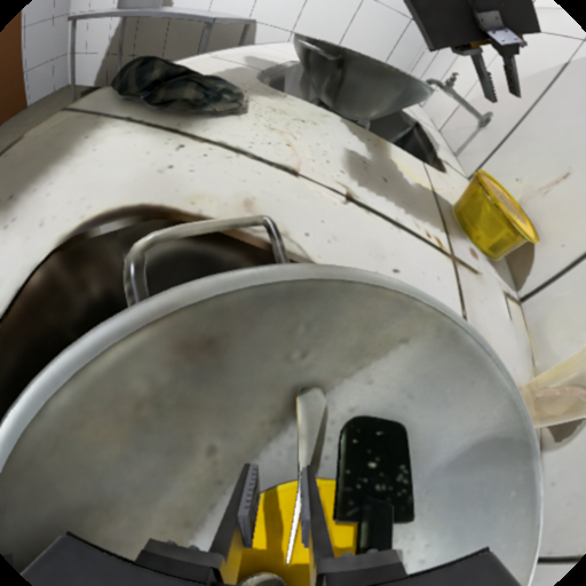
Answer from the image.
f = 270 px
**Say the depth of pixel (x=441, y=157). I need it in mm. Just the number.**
459

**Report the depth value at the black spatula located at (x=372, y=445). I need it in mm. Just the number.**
158

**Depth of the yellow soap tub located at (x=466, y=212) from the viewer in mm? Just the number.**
283

